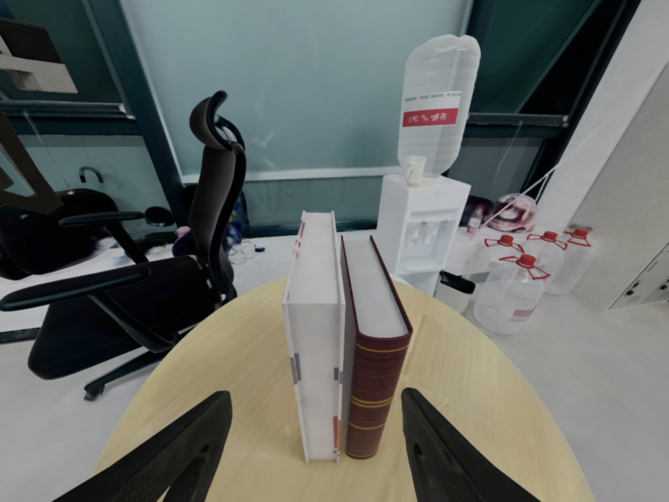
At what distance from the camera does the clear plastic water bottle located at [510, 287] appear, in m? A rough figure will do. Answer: 1.11 metres, roughly.
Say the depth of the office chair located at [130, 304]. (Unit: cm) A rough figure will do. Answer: Approximately 79 centimetres.
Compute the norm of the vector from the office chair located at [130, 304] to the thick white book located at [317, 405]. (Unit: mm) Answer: Around 950 millimetres.
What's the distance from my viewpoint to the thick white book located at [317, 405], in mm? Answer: Its depth is about 197 millimetres.
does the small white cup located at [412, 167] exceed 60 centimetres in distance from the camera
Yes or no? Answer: Yes
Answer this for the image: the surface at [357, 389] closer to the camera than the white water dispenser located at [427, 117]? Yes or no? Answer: Yes
